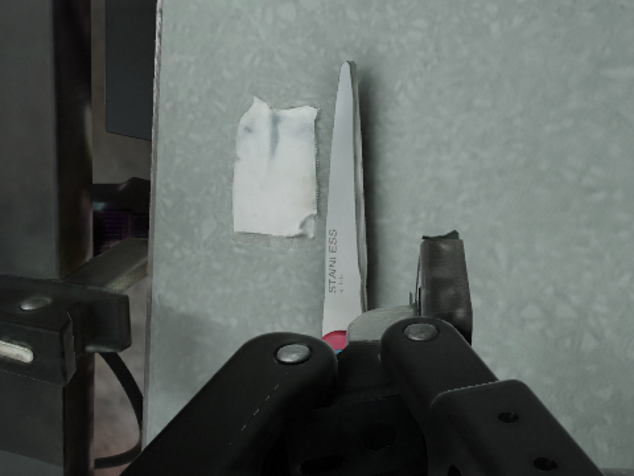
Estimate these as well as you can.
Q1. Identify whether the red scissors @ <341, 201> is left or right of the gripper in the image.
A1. Should be left.

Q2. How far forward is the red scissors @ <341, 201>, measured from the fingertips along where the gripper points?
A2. About 68 mm, forward only.

